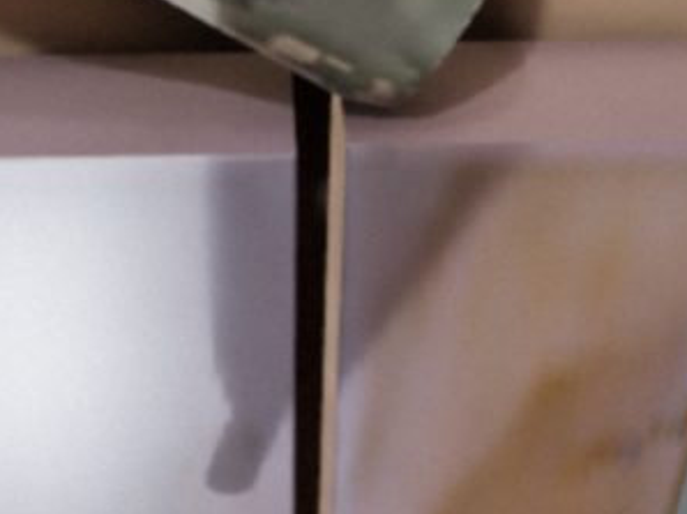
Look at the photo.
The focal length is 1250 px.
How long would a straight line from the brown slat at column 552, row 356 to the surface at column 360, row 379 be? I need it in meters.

Around 0.020 m.

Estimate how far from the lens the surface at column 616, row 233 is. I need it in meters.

Around 0.121 m.

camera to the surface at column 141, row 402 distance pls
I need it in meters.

Around 0.129 m.

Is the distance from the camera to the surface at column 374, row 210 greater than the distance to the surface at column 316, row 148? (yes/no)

No.

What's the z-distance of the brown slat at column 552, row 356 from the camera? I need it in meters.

Around 0.129 m.

